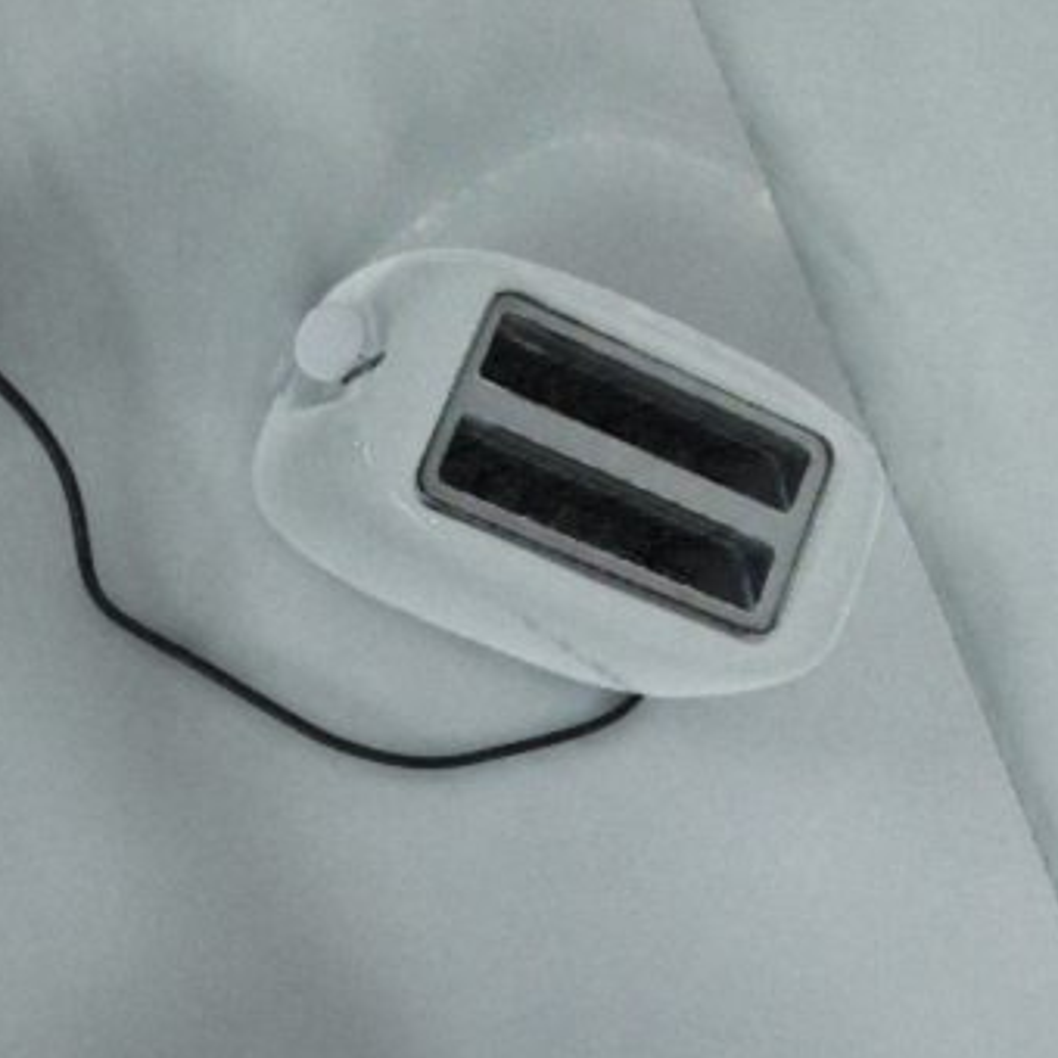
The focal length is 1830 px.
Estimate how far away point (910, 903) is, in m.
0.913
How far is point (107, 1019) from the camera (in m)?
0.761
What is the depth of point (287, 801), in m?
0.797
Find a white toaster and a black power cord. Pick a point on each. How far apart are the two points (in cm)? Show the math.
White toaster: pixel (533, 452), depth ≈ 71.0 cm
Black power cord: pixel (172, 648), depth ≈ 76.8 cm
Offset across the image ≈ 17.9 cm
Depth offset = 76.8 - 71.0 = 5.8 cm
Total distance = sqrt(offset across the image^2 + depth offset^2) = sqrt(17.9^2 + 5.8^2) = 18.8 cm
